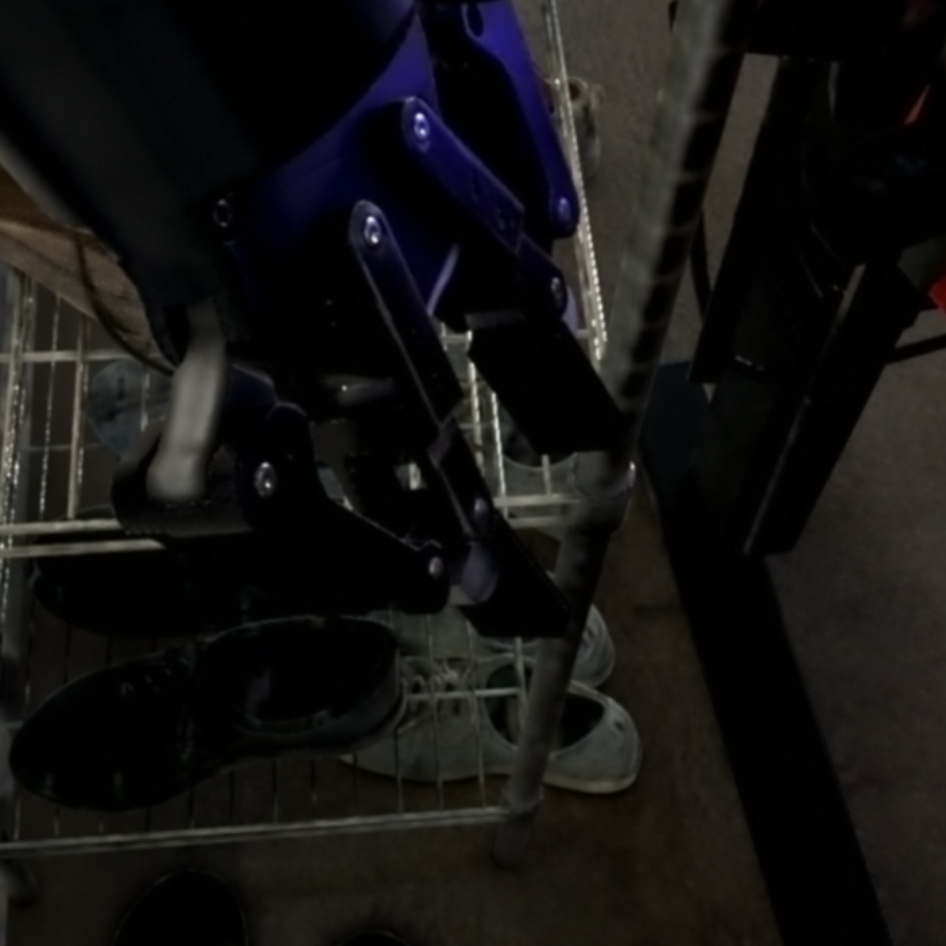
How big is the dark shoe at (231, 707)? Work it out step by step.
Real size ≈ 27.8 cm
Endpoints: (9, 768), (398, 662)
Size in the image = √((398 - 9)² + (768 - 662)²) = 403 px
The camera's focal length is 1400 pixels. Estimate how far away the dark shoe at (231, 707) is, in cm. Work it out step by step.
Distance = focal length × real size / size in the image = 1400 × 27.8 / 403 = 96.6 cm
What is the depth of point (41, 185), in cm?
21.0
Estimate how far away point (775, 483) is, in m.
0.641
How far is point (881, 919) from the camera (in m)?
1.073
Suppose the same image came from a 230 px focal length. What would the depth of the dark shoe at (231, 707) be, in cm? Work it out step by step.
Distance = focal length × real size / size in the image = 230 × 27.8 / 403 = 15.9 cm
